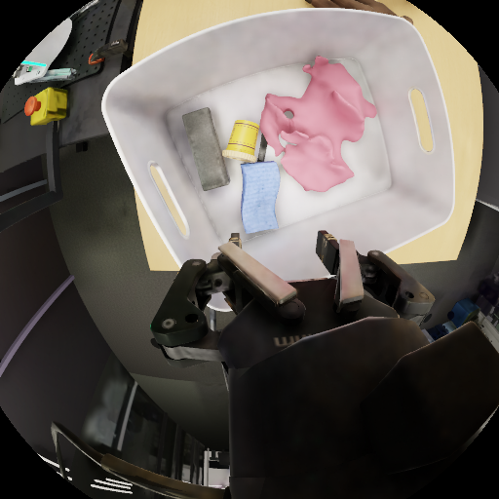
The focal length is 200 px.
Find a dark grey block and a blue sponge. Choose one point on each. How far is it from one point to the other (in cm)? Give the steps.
Dark grey block: at (204, 131), depth ≈ 25.3 cm
Blue sponge: at (265, 196), depth ≈ 31.0 cm
Gap in the image plane ≈ 12.5 cm
Depth gap = 31.0 - 25.3 = 5.7 cm
Total distance = √(gap in the image plane² + depth gap²) = √(12.5² + 5.7²) = 13.7 cm
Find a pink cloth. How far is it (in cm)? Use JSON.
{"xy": [317, 162], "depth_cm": 28.0}
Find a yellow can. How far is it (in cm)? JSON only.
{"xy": [249, 137], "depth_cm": 25.2}
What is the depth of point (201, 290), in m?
0.119
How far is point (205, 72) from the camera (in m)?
0.183
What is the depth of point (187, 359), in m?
0.078
